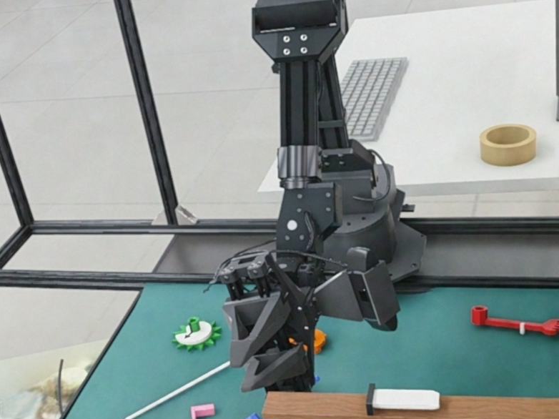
Is the breadth of the tape roll at <494, 151> smaller than 0.2 ft? Write 1 for yes and 0 for no. 0
Can you tell me which is farther away, the tape roll at <494, 151> or the star wheel at <205, 330>? The tape roll
